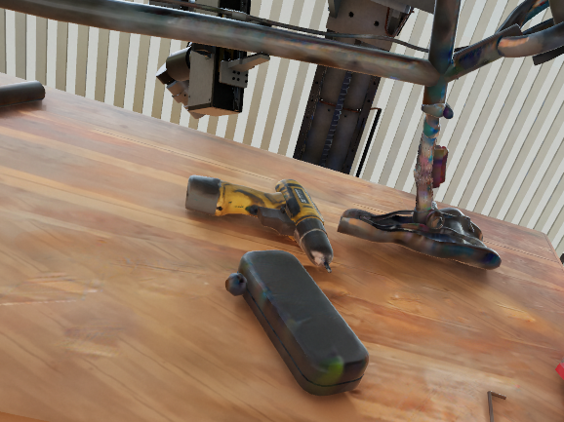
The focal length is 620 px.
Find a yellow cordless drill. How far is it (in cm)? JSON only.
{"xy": [280, 210], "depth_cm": 89.3}
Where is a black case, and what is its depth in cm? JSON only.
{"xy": [300, 303], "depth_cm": 71.7}
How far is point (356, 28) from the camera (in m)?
1.25
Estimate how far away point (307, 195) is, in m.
0.93
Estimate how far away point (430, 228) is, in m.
0.96
